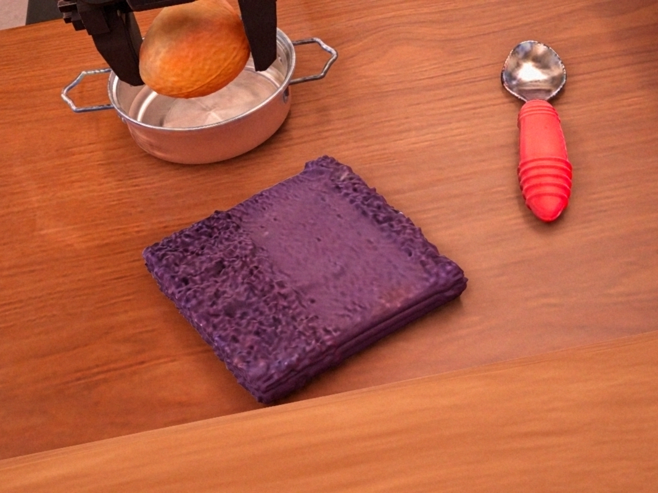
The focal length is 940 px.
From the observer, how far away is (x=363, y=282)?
39.3cm

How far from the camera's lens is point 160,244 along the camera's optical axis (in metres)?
0.42

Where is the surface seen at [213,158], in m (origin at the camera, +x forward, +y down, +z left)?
(0.475, -0.045, 0.059)

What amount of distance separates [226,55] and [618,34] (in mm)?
234

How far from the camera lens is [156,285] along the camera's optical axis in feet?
1.41

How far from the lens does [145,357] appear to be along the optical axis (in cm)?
40.0

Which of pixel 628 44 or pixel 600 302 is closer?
pixel 600 302

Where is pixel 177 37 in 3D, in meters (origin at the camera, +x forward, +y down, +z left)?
(0.404, -0.091, 0.066)

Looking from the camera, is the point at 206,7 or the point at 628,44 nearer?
the point at 206,7

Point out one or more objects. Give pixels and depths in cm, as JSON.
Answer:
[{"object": "spoon", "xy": [552, 182], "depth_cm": 42.4}, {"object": "purple cloth", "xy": [296, 318], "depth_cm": 38.2}]

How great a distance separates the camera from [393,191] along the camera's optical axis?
0.45 meters

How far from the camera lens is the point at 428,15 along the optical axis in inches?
21.78

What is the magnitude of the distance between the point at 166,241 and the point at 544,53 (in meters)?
0.23

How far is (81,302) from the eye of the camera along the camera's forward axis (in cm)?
42.6

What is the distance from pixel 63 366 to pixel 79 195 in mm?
110

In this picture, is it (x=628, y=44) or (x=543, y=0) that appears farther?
(x=543, y=0)

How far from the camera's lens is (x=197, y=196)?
0.47m

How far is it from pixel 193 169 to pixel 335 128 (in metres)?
0.08
